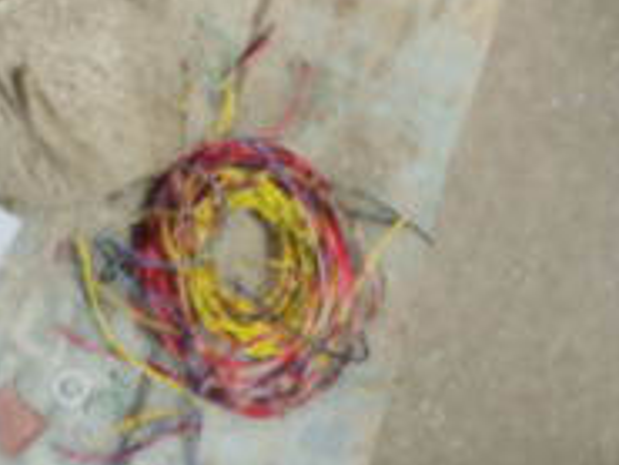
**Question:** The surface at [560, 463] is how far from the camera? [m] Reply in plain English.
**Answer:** 1.946 m or so.

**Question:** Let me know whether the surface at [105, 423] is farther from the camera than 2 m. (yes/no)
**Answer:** no

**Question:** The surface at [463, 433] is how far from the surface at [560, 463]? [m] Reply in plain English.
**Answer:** About 0.276 m, straight-line.

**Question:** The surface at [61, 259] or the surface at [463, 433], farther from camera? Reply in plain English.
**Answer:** I'd go with the surface at [463, 433].

